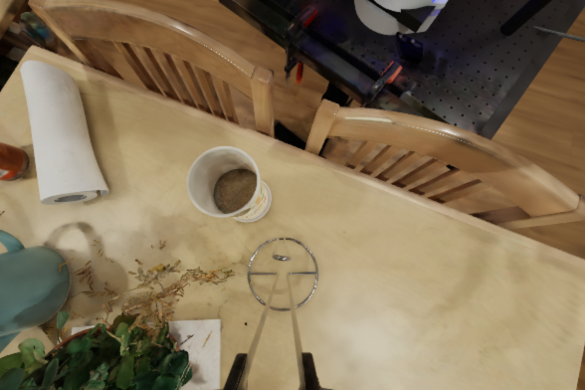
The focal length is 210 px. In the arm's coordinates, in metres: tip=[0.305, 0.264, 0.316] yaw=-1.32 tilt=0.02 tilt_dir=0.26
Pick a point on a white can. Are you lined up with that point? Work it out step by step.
White can: at (219, 175)
Spot straight below the gripper: (280, 270)
Error right in the image ≈ -0.098 m
Error up in the image ≈ 0.168 m
Image right, in the arm's axes = (cos(yaw), sin(yaw)) = (cos(-1.32), sin(-1.32)) = (0.248, -0.969)
Image up, in the arm's axes = (-sin(yaw), cos(yaw)) = (0.969, 0.248)
Move = error right × image right + error up × image up = -0.098 × (0.248, -0.969) + 0.168 × (0.969, 0.248) = (0.138, 0.137) m
Goal = tip + move = (0.305, 0.264) + (0.138, 0.137) = (0.443, 0.401) m
Length of the move = √(0.138² + 0.137²) = 0.194 m
Lined up (within 0.02 m)? 0.194 ≥ 0.02, so no
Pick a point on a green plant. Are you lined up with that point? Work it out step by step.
Green plant: at (137, 359)
Spot straight below the gripper: (280, 270)
Error right in the image ≈ -0.159 m
Error up in the image ≈ -0.064 m
Image right, in the arm's axes = (cos(yaw), sin(yaw)) = (cos(-1.32), sin(-1.32)) = (0.248, -0.969)
Image up, in the arm's axes = (-sin(yaw), cos(yaw)) = (0.969, 0.248)
Move = error right × image right + error up × image up = -0.159 × (0.248, -0.969) + (-0.064) × (0.969, 0.248) = (-0.101, 0.138) m
Goal = tip + move = (0.305, 0.264) + (-0.101, 0.138) = (0.204, 0.402) m
Length of the move = √((-0.101)² + 0.138²) = 0.171 m
Lined up (within 0.02 m)? 0.171 ≥ 0.02, so no
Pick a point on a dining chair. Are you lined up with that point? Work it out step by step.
Dining chair: at (450, 143)
Spot straight below the gripper: (280, 270)
Error right in the image ≈ 0.281 m
Error up in the image ≈ 0.223 m
Image right, in the arm's axes = (cos(yaw), sin(yaw)) = (cos(-1.32), sin(-1.32)) = (0.248, -0.969)
Image up, in the arm's axes = (-sin(yaw), cos(yaw)) = (0.969, 0.248)
Move = error right × image right + error up × image up = 0.281 × (0.248, -0.969) + 0.223 × (0.969, 0.248) = (0.286, -0.217) m
Goal = tip + move = (0.305, 0.264) + (0.286, -0.217) = (0.591, 0.047) m
Length of the move = √(0.286² + (-0.217)²) = 0.359 m
Lined up (within 0.02 m)? 0.359 ≥ 0.02, so no
